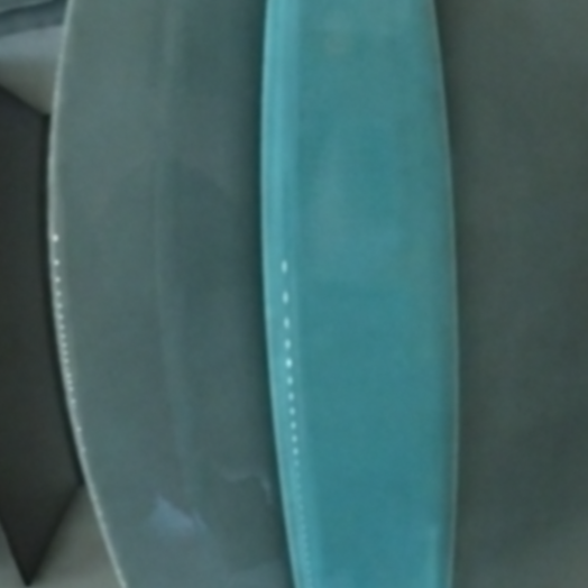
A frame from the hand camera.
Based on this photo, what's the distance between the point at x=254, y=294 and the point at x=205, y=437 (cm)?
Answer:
2.7
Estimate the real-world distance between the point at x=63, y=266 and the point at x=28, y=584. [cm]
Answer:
31.7
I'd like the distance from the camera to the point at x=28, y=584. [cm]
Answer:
26.2
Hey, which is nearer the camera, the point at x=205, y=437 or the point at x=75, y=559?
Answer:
point at x=205, y=437
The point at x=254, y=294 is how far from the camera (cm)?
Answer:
8.0
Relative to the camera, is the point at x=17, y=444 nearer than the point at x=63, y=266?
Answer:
no
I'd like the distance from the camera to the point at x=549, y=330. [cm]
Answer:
8.8
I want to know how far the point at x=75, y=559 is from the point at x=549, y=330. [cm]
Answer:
36.2
